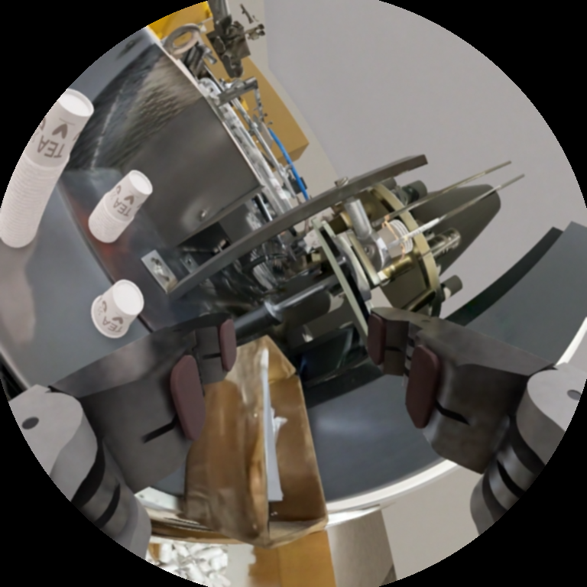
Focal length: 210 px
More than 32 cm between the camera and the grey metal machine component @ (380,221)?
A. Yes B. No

B

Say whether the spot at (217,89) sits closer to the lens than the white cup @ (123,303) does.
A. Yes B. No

B

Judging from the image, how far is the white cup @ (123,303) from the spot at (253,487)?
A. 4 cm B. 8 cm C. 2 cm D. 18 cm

D

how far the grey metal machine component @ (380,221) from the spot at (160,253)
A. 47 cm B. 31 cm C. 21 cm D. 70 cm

B

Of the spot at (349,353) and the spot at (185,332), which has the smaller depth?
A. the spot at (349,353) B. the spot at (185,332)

B

